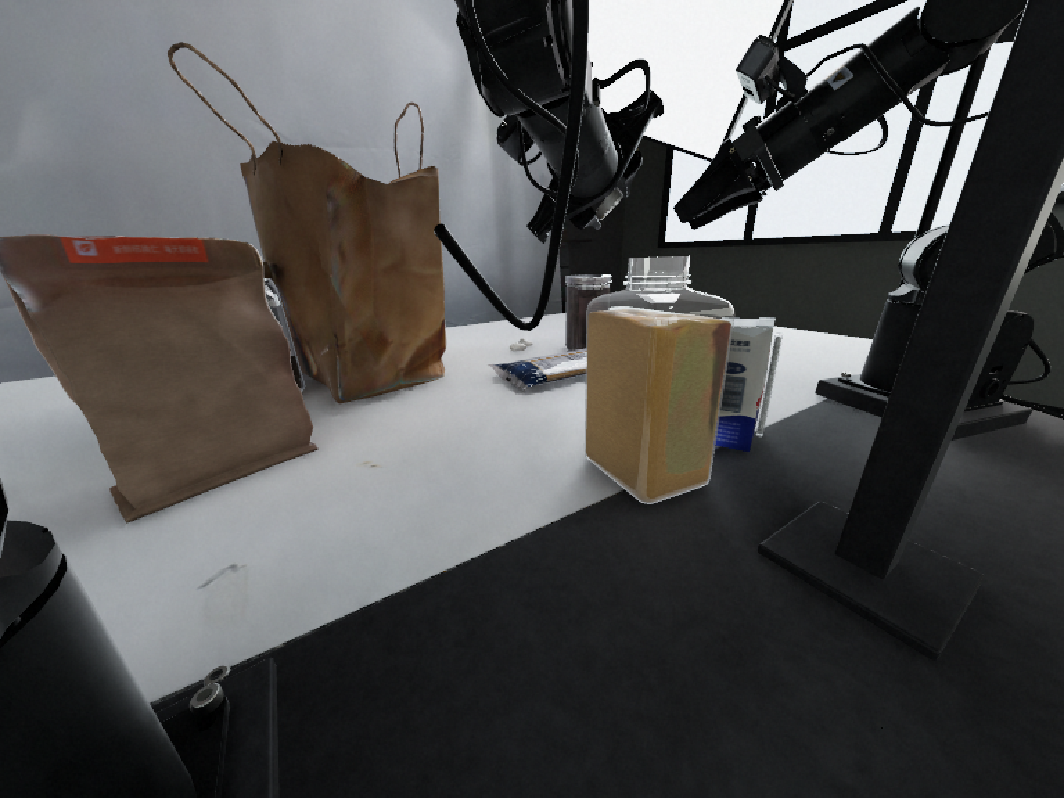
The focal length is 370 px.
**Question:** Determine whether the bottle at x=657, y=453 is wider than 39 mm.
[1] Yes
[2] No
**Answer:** 1

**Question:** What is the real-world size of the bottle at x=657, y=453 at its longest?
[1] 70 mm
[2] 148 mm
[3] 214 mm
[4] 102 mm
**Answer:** 2

